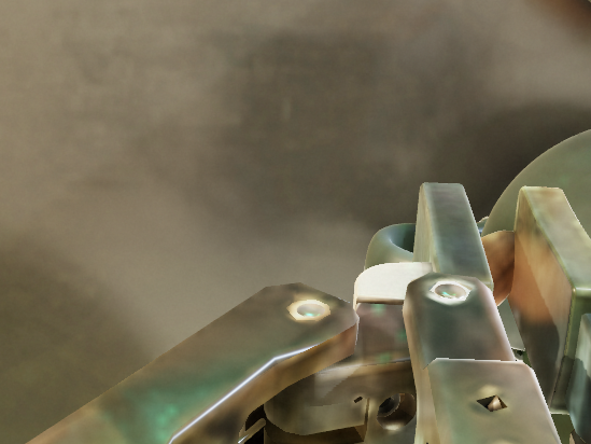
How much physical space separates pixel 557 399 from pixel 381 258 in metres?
0.112

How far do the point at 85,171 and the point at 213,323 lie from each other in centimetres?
21.1

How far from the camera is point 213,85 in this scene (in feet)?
1.026

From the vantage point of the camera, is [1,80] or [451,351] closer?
[451,351]

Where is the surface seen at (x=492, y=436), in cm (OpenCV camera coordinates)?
(1.8, 2.0, 9.1)

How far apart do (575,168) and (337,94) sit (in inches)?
3.60

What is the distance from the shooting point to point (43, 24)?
307 millimetres

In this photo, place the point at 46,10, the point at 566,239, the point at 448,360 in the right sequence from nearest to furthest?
1. the point at 448,360
2. the point at 566,239
3. the point at 46,10

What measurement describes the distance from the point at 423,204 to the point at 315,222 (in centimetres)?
16.3

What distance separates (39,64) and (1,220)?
0.174ft

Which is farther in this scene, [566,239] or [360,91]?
[360,91]

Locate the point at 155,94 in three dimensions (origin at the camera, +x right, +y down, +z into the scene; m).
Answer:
(-0.045, -0.041, 0.313)

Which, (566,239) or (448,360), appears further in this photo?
(566,239)

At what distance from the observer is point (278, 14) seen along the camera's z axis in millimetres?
309

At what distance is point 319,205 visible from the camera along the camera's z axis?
1.054 ft

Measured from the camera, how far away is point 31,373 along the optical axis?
32.8 cm

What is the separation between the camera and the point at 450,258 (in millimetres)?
140

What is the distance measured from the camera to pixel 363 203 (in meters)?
0.321

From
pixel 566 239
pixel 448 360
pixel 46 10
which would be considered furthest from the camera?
pixel 46 10

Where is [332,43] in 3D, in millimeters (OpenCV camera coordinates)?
(12, -58, 312)

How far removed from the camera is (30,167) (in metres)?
0.316

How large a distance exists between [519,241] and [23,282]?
8.08 inches

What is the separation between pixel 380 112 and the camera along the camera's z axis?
1.037ft
